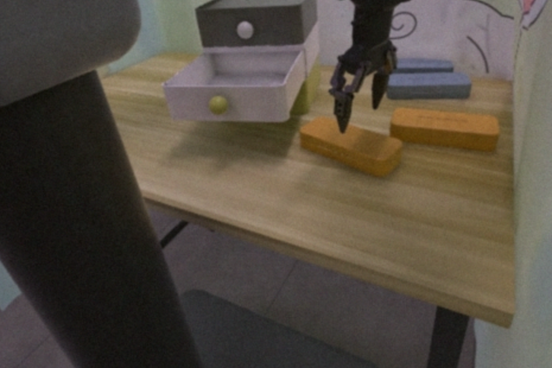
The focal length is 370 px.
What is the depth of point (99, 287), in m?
0.34
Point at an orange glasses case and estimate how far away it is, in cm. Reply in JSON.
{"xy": [379, 157], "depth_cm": 52.9}
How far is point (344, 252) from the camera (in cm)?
42.6
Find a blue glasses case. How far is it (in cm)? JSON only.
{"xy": [446, 84], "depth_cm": 73.3}
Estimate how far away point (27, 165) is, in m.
0.27
